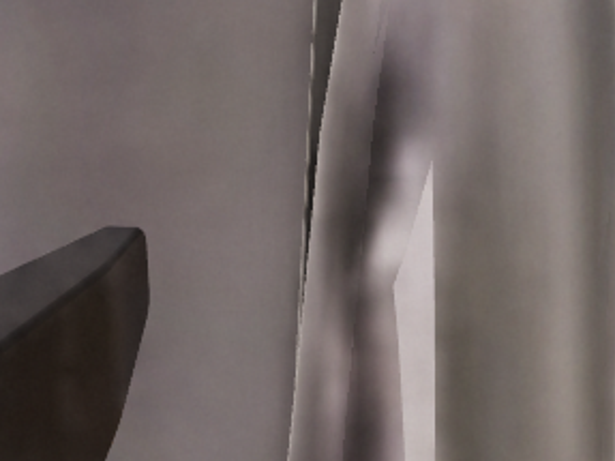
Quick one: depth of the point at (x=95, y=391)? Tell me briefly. 9.5 cm, roughly.
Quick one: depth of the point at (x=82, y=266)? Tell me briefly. 9.4 cm, roughly.
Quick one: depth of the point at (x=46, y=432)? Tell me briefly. 8.6 cm, roughly.
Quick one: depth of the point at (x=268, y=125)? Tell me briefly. 17.6 cm, roughly.
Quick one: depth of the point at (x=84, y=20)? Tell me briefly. 17.9 cm, roughly.
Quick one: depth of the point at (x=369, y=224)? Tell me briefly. 13.3 cm, roughly.
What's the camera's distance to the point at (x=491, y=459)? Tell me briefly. About 13.2 cm.
